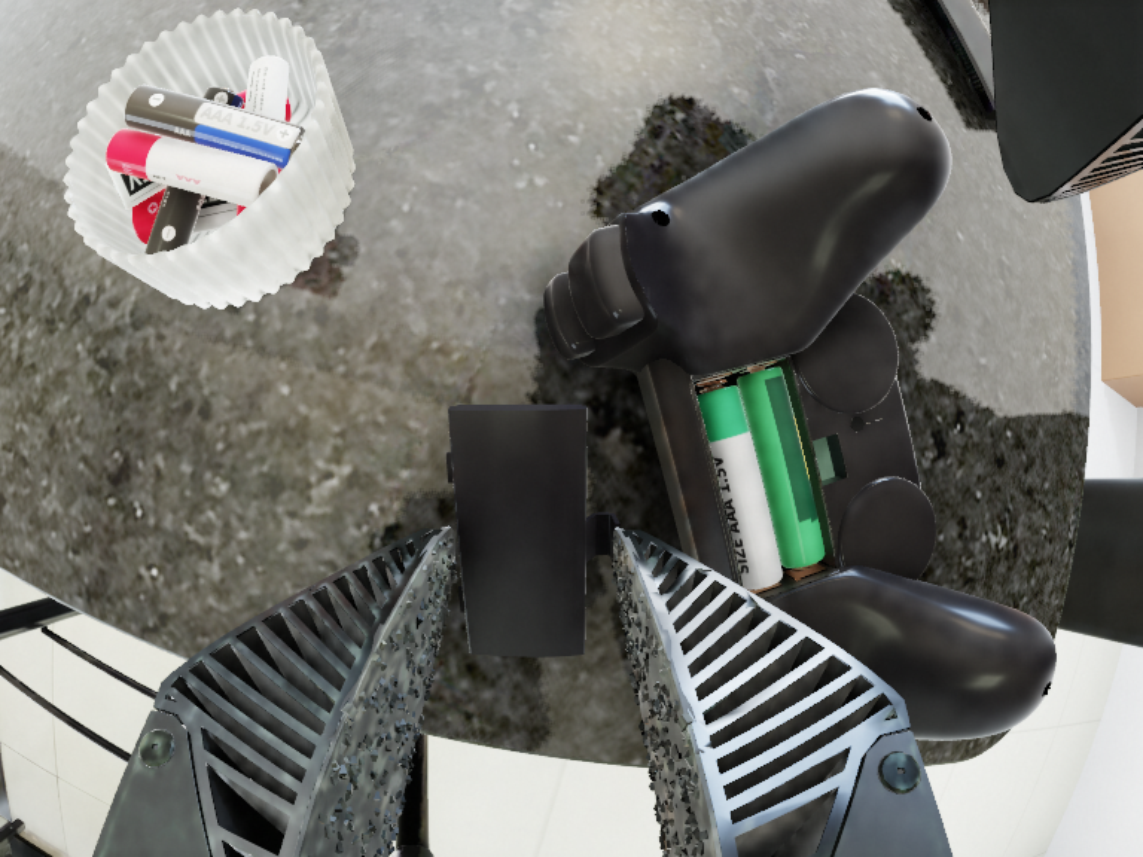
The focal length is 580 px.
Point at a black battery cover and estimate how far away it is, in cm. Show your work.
Location: (515, 592)
Edges: (457, 536), (618, 520)
Size in pixels = √((618 - 457)² + (536 - 520)²) = 162 px
Physical size ≈ 2.7 cm
Depth = focal length × physical size / size in pixels = 580 × 2.7 / 162 = 9.7 cm
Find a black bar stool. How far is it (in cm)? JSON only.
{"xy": [40, 613], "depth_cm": 25.8}
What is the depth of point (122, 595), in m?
0.120
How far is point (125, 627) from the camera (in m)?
0.119
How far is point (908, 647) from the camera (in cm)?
10.4
